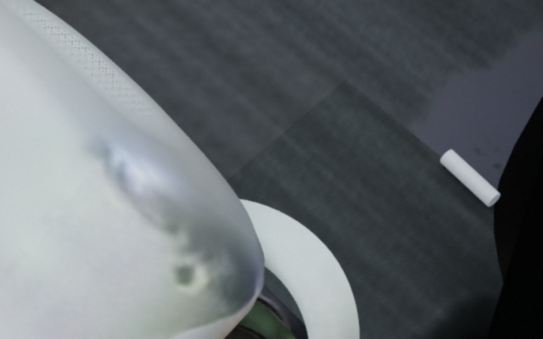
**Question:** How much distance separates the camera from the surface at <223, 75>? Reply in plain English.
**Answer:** Relative to the camera, the surface at <223, 75> sits at a depth of 5.4 feet.

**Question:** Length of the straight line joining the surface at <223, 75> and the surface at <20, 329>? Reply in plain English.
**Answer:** Taking depth into account, the surface at <223, 75> and the surface at <20, 329> are 4.3 feet apart.

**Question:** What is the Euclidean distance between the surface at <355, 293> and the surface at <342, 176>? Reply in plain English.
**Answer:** The estimated distance from the surface at <342, 176> to the surface at <355, 293> is 0.5 feet.

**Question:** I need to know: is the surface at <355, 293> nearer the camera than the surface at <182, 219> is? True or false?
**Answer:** false

